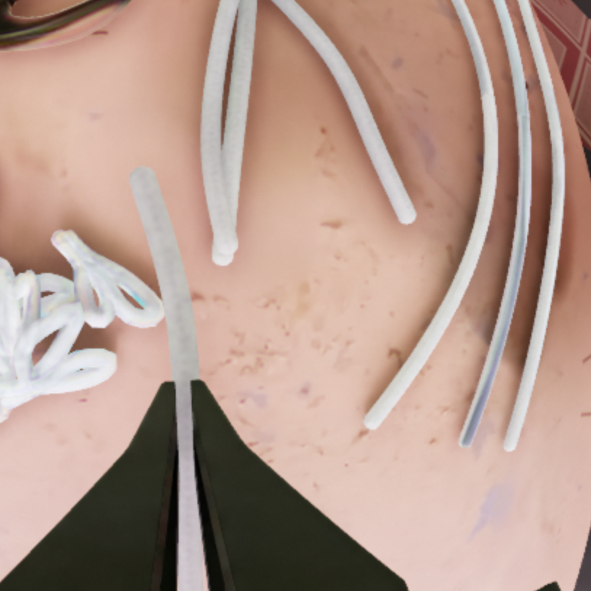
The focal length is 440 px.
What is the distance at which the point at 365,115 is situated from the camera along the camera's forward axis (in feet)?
0.52

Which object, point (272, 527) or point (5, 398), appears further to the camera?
point (5, 398)

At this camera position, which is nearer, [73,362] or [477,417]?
[73,362]

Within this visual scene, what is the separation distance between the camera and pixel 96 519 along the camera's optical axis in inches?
1.96

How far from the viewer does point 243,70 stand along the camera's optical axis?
0.14m

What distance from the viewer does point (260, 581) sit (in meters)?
0.04

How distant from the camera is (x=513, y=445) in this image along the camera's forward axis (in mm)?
175

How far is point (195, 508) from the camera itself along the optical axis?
0.10 meters

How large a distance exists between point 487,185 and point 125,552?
0.18 meters

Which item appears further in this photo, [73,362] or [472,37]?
[472,37]

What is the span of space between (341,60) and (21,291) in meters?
0.15

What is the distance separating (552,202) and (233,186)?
6.09 inches

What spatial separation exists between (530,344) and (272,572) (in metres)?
0.17

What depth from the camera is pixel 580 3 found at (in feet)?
0.46

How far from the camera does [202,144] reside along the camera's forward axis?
14.4 cm

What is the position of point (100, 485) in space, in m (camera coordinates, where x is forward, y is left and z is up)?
(0.057, 0.028, -0.030)

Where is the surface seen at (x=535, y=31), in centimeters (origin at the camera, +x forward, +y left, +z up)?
(19.0, -14.3, 13.9)

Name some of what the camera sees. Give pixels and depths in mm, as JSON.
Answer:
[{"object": "bowed fuzzy craft stem", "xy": [221, 23], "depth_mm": 143}, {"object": "white craft stem", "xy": [310, 26], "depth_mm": 155}]
